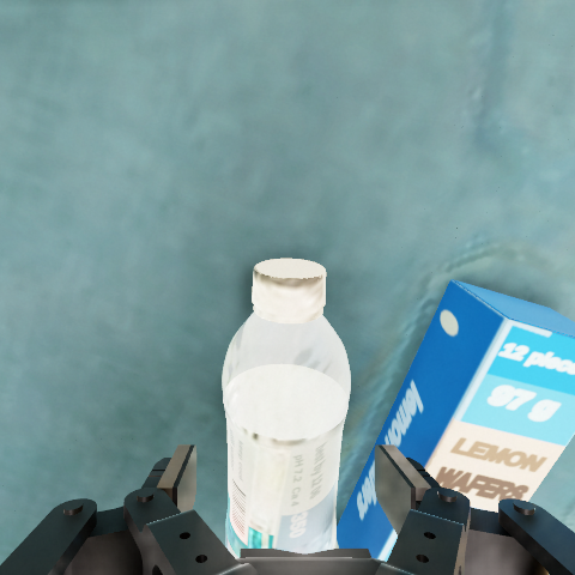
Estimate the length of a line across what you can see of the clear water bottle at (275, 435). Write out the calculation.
True size ≈ 5.1 cm
Edges: (227, 435), (342, 435)
Size in pixels = 342 - 227 = 115 px
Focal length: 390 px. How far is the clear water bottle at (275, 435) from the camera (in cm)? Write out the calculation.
Distance = focal length × true size / size in pixels = 390 × 5.1 / 115 = 17.3 cm
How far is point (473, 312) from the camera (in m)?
0.17
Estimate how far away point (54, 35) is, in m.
0.16
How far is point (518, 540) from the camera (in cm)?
10.2
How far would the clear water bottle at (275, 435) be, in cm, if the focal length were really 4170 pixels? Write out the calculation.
Distance = focal length × true size / size in pixels = 4170 × 5.1 / 115 = 184.9 cm
